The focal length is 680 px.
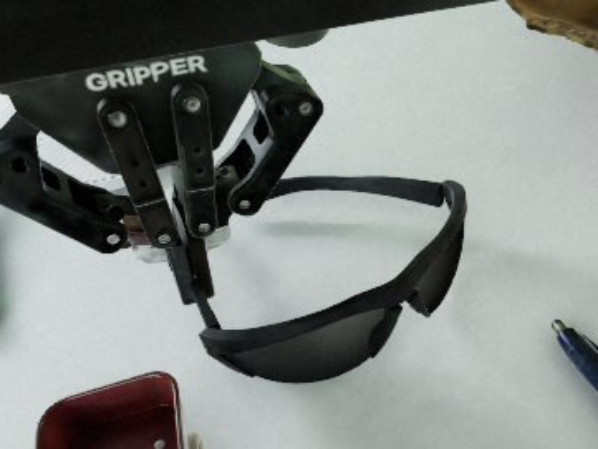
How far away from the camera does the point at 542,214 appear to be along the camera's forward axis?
0.331 meters

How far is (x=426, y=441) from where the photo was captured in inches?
10.01

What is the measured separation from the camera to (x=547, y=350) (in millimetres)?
272

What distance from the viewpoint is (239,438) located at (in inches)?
10.82

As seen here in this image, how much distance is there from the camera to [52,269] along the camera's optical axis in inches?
14.87

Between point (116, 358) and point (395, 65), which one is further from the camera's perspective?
point (395, 65)

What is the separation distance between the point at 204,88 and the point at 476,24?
292 millimetres

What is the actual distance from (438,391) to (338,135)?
0.632 ft

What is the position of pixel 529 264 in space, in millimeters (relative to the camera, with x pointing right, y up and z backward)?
(108, -18, -309)

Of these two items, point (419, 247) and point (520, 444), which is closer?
point (520, 444)

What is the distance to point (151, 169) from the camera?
0.256m

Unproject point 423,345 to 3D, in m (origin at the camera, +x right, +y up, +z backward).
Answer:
(0.054, -0.053, -0.288)

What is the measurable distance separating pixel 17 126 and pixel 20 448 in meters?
0.139

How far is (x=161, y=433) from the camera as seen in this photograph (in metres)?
0.251

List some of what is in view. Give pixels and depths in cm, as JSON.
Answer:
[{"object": "black sunglasses", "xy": [342, 338], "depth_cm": 26.2}]

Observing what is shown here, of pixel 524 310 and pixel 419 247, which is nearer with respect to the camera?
pixel 524 310

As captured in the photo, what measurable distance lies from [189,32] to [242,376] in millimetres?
184

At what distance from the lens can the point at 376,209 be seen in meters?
0.359
